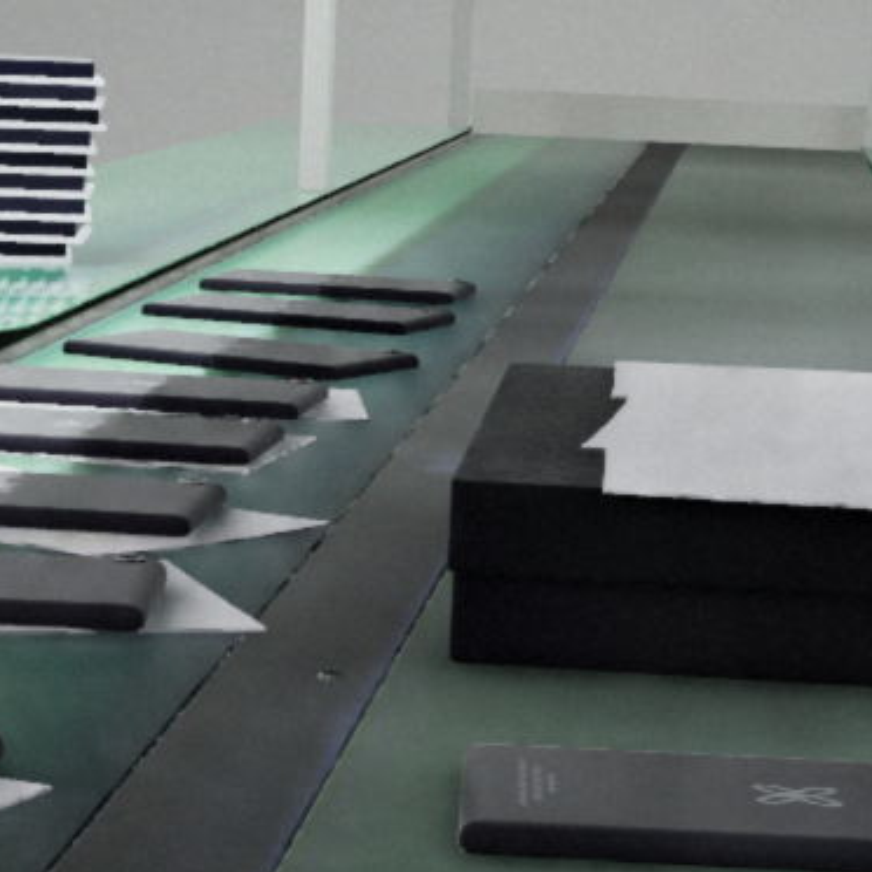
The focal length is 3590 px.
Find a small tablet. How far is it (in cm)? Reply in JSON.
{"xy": [397, 291], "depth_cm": 284.2}
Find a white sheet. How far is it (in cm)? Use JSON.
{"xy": [685, 474], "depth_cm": 135.9}
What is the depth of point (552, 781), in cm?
111.5
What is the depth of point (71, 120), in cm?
294.5
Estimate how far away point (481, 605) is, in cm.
134.5
